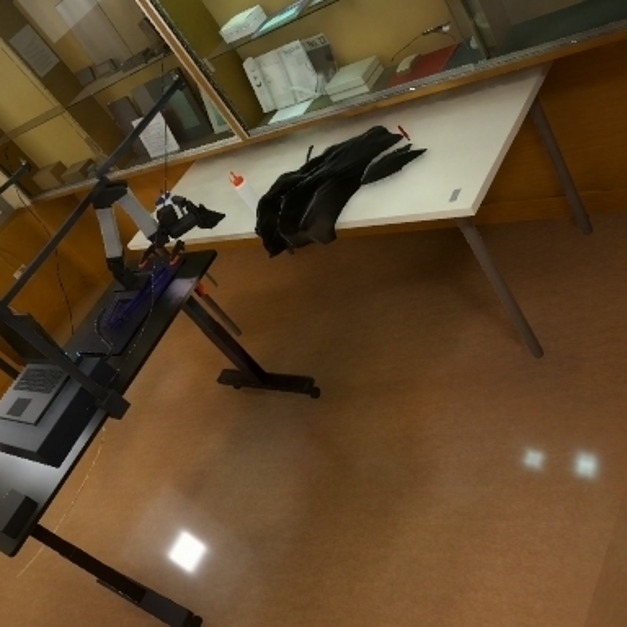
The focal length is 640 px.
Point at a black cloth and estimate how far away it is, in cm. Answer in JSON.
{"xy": [293, 208], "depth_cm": 225.7}
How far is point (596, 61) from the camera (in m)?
2.064
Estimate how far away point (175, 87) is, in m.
2.042
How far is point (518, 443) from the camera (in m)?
2.052
